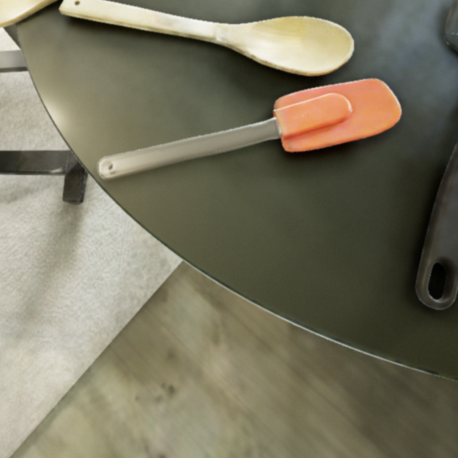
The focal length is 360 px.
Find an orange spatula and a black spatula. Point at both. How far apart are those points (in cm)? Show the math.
Orange spatula: at (338, 115), depth ~ 29.1 cm
Black spatula: at (456, 201), depth ~ 25.4 cm
Difference in the image plane ~ 9.8 cm
Depth difference = 29.1 - 25.4 = 3.7 cm
Distance = sqrt(difference in the image plane**2 + depth difference**2) = sqrt(9.8**2 + 3.7**2) = 10.5 cm
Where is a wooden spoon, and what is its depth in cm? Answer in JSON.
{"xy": [268, 39], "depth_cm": 33.5}
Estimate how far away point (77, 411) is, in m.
0.996
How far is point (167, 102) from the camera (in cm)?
34.2
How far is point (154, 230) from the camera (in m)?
0.306
